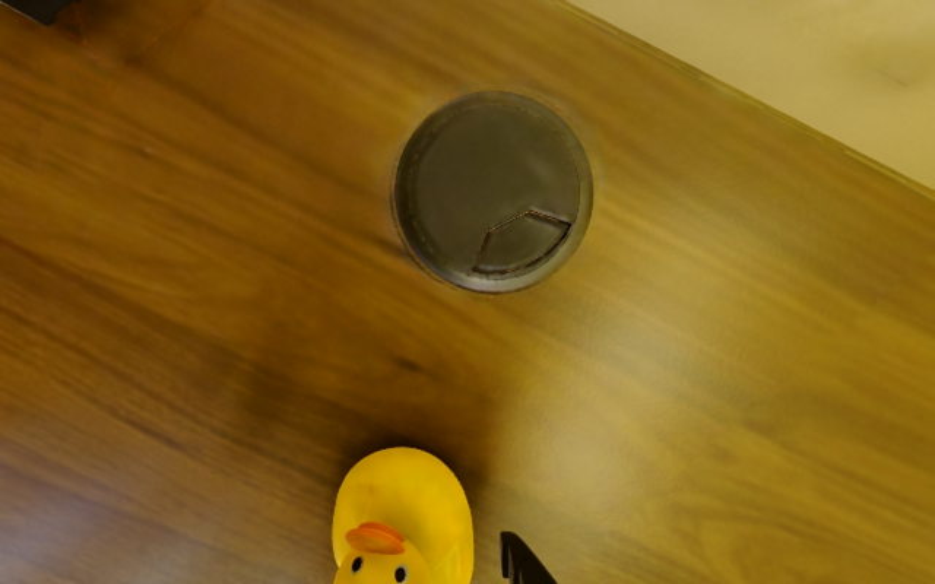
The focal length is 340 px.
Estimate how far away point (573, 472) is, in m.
0.132
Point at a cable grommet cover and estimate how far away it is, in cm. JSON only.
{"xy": [548, 174], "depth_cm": 11.9}
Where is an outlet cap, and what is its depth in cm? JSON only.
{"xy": [542, 234], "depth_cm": 12.2}
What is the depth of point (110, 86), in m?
0.124
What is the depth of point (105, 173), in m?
0.127
